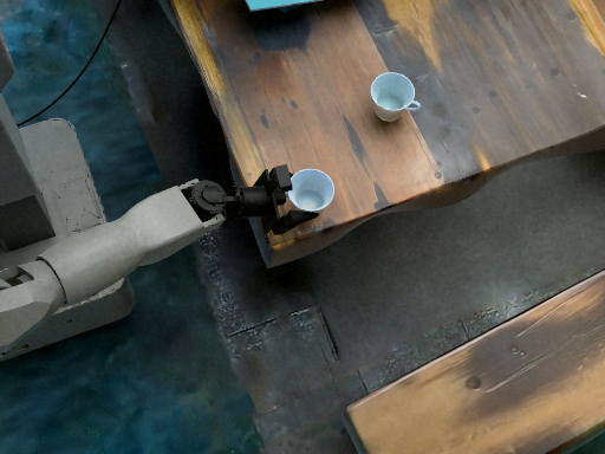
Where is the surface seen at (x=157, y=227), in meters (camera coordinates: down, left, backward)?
(0.001, 0.246, -1.707)

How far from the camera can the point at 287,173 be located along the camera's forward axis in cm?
178.6

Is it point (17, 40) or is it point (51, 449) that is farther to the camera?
point (17, 40)

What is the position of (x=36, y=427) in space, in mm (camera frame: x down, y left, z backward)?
(494, 657, -2474)

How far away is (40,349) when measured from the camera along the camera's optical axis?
255.0 cm

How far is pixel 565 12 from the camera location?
214.1 cm

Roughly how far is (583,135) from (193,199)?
0.821 m

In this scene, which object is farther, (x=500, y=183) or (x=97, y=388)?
(x=500, y=183)

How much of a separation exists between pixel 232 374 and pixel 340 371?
0.275 metres

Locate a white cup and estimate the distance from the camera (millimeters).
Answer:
[312,199], 1939 millimeters

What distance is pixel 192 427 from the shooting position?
2.483 metres

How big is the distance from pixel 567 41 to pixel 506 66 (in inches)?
5.62

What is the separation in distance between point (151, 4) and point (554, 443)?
170.6cm

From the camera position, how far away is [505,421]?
2124 mm

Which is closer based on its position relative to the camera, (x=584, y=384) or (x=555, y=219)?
(x=584, y=384)

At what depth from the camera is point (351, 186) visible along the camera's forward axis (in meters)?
1.988

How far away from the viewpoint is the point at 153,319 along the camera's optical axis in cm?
258.7

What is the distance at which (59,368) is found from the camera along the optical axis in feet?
8.308
